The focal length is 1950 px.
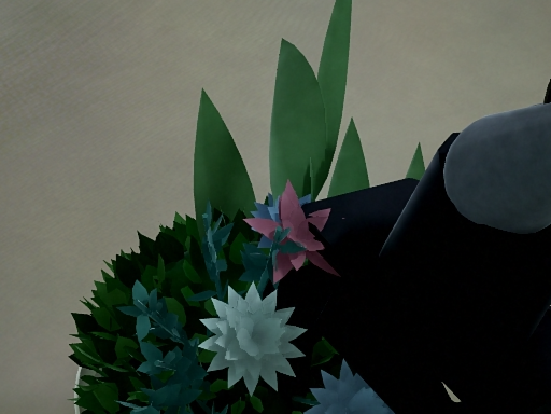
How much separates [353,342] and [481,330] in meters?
0.044

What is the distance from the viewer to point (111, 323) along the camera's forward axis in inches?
27.82

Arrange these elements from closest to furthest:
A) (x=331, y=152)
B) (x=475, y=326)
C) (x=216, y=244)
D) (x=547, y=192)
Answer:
1. (x=547, y=192)
2. (x=475, y=326)
3. (x=216, y=244)
4. (x=331, y=152)

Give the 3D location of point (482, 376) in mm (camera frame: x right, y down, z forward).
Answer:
(65, 53, 611)

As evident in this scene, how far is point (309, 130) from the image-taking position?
2.244 feet

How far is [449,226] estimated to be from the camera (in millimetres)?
604

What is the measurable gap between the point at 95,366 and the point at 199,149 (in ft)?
0.285

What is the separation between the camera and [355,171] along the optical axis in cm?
71.2

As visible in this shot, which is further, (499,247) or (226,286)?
(226,286)

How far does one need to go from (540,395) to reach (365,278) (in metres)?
0.067

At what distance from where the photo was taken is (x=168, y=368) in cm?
63.7

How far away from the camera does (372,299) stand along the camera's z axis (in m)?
0.625

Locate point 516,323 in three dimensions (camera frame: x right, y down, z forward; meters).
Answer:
(0.076, 0.037, 0.619)

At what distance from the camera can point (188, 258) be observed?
717mm

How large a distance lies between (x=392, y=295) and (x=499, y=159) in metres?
0.071

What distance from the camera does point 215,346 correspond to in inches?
24.50

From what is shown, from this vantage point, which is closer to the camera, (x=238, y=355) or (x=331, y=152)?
(x=238, y=355)
